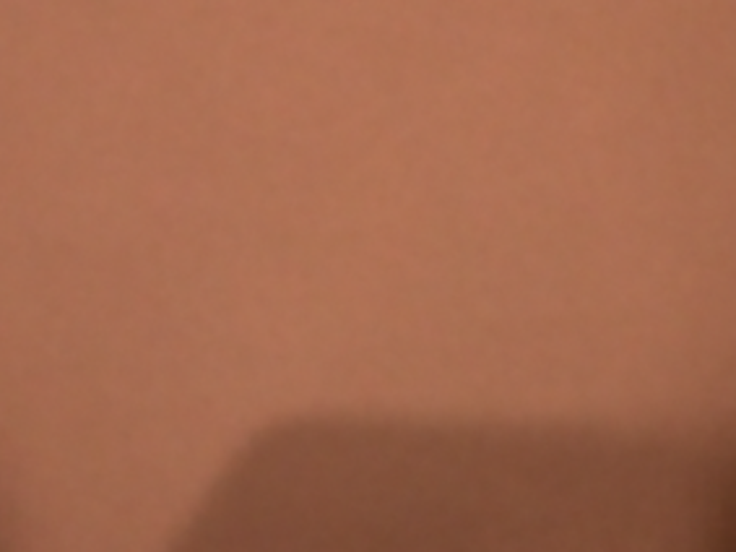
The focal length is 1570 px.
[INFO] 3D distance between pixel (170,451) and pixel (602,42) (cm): 3.5
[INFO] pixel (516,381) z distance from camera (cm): 9.1
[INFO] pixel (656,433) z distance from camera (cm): 9.0
